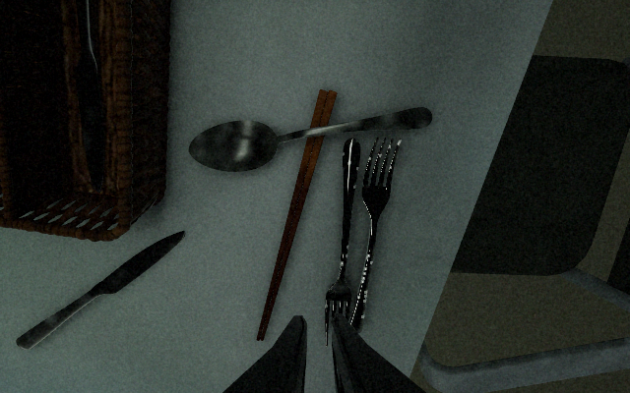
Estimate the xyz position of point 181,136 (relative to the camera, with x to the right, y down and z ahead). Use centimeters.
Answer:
(-11.1, -5.0, 21.4)

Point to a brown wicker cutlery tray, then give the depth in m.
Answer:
(136,143), 0.178 m

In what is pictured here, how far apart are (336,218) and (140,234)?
17.9 cm

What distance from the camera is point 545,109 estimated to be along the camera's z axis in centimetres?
47.8

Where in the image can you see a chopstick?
(299,179)

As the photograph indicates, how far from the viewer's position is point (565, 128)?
48.6cm

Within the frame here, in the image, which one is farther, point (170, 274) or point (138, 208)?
point (170, 274)

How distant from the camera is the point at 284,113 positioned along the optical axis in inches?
8.27

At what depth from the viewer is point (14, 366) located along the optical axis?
26.9cm

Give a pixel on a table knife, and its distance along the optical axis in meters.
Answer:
(86, 99), 0.199 meters

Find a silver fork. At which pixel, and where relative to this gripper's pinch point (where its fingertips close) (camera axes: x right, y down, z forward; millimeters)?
(351, 166), offset (28, -88, 93)

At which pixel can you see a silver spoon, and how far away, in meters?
(244, 144), 0.214 meters

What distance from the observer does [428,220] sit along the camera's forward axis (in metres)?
0.23

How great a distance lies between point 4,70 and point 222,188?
0.15 meters

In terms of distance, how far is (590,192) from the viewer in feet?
1.69

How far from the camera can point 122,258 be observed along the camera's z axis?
240 millimetres

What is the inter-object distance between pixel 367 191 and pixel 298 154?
0.220 ft

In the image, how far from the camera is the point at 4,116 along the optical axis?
168mm

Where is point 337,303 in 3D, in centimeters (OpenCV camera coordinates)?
(2.2, 10.5, 25.3)

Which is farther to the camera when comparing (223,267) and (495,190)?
(495,190)

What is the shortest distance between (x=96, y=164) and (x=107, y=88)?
0.06m
